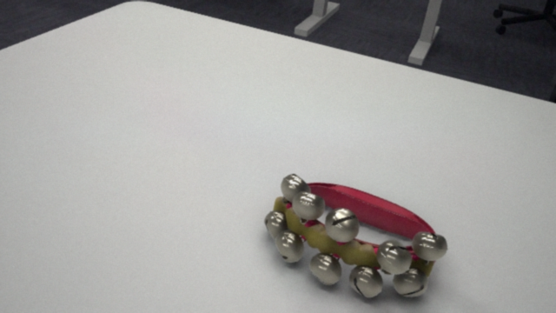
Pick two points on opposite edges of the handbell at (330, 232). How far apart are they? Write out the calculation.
Actual size ≈ 9.9 cm
Opposite edges: (272, 210), (431, 271)
Size in the image = √((431 - 272)² + (271 - 210)²) = 170 px
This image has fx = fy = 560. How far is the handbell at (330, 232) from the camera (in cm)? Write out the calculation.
Depth = focal length × actual size / size in the image = 560 × 9.9 / 170 = 32.6 cm
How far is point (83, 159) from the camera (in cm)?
40.0
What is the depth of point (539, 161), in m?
0.479
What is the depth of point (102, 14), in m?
0.660
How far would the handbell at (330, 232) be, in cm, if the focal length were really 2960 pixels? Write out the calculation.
Depth = focal length × actual size / size in the image = 2960 × 9.9 / 170 = 172.4 cm
